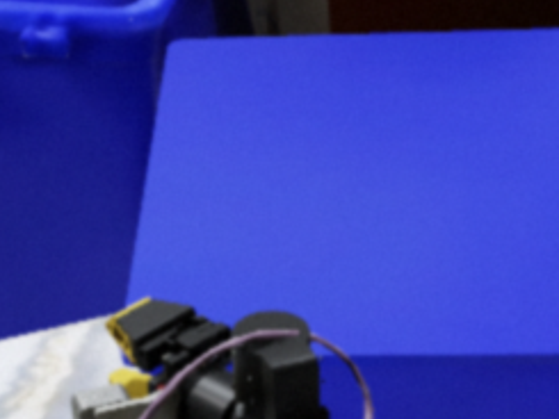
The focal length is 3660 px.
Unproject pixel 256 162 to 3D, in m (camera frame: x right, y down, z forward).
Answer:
(-0.019, -0.039, 3.081)

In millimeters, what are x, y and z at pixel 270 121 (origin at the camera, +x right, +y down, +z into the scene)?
(-8, -75, 3145)

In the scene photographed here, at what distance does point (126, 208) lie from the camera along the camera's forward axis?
4129 millimetres

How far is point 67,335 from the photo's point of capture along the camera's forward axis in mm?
3270

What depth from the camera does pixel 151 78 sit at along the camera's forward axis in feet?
13.293

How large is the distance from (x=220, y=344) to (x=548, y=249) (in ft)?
1.397

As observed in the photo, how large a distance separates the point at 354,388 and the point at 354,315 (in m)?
0.059

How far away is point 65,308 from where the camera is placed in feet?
13.867

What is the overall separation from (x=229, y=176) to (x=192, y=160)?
4.4 cm

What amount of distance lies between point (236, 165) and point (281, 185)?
0.055 m

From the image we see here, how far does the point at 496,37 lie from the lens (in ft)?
10.704

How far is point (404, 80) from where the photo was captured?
10.494ft

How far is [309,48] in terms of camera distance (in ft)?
10.707

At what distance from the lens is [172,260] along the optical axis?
9.648 feet

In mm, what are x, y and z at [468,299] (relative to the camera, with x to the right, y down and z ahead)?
(148, 71, 2866)

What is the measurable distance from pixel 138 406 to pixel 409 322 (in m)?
0.272

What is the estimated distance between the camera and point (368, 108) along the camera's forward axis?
3.157 meters
